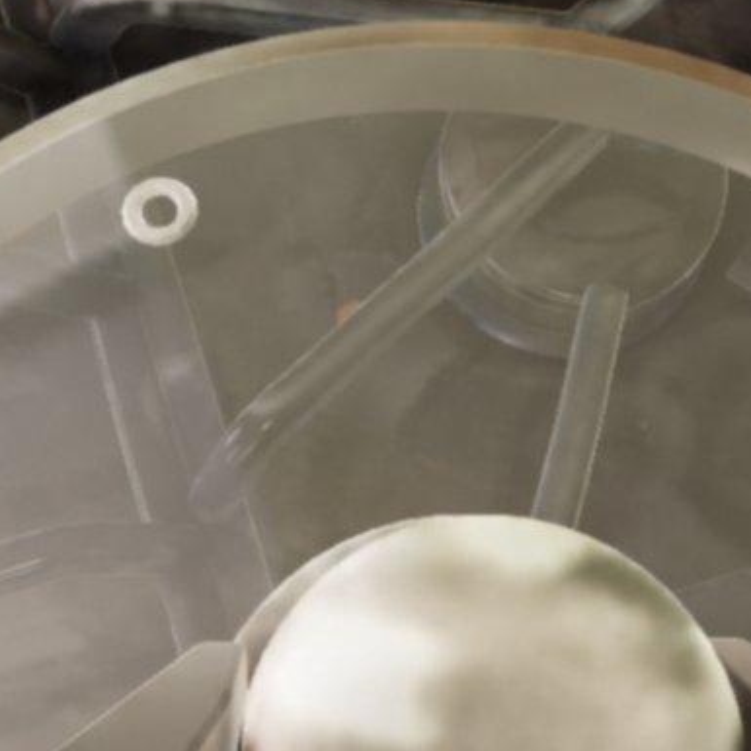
Prompt: Gripper-to-stovetop located at (24, 61) alignment offset, please. I need it in cm.
Response: left by 8.0, up by 4.8

Prompt: By how much should the gripper move forward to bring its tips level with the stovetop located at (24, 61), in cm?
Response: 19.8

